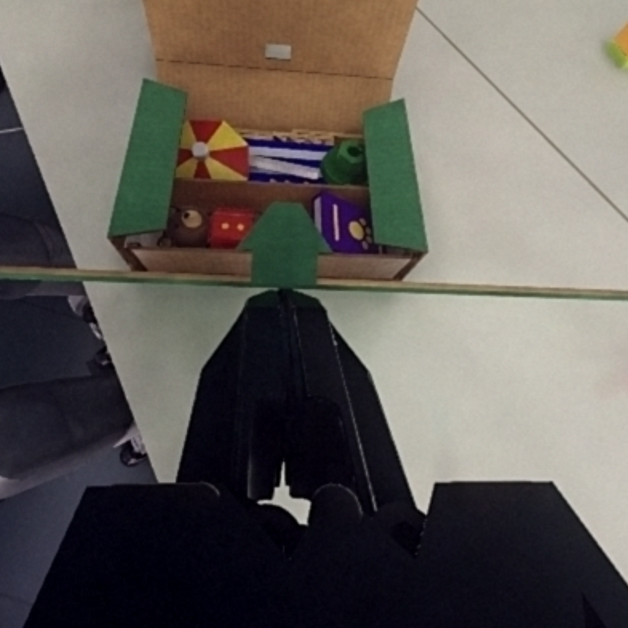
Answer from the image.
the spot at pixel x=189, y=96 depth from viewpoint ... 0.25 meters
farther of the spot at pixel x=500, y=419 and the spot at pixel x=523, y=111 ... the spot at pixel x=523, y=111
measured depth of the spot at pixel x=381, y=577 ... 0.02 meters
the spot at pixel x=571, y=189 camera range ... 0.31 meters
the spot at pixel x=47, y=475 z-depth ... 0.30 meters
